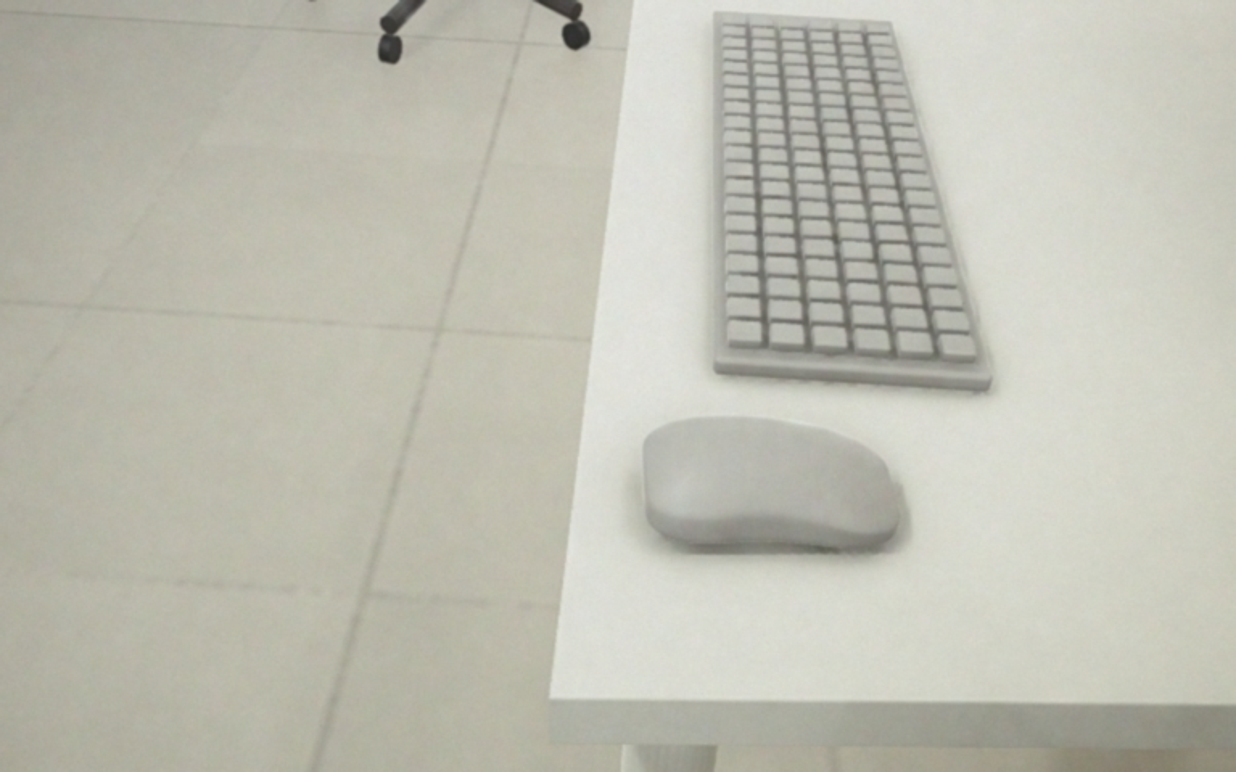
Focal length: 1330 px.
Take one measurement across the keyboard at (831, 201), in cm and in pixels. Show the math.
Actual size ≈ 12.4 cm
Edge pixels: (713, 202), (942, 201)
Size in pixels = √((942 - 713)² + (202 - 201)²) = 229 px
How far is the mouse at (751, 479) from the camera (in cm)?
52.0
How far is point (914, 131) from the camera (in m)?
0.762
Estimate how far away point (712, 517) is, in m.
0.492
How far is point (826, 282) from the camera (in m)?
0.630
